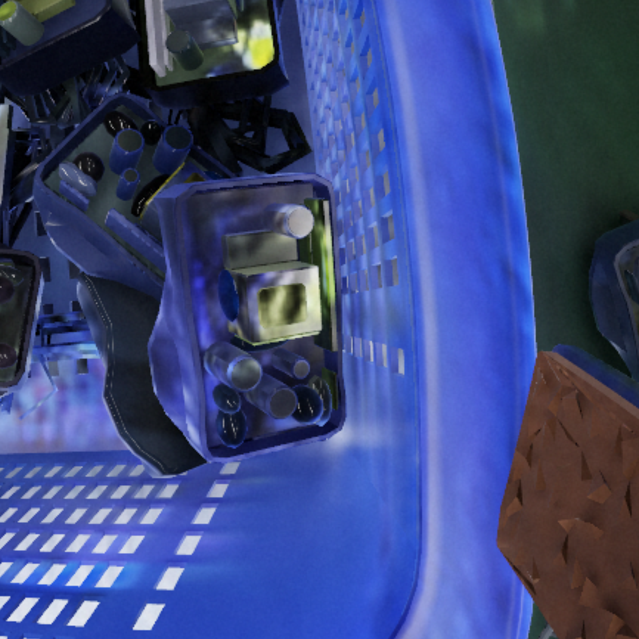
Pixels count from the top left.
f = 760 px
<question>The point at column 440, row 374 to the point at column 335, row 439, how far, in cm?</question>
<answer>roughly 13.9cm</answer>
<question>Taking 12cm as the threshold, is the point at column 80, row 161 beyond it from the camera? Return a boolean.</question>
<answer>true</answer>
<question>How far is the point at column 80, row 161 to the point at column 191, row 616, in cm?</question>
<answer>I get 13.0cm.</answer>
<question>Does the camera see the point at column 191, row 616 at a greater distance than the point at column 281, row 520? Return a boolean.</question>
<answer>false</answer>
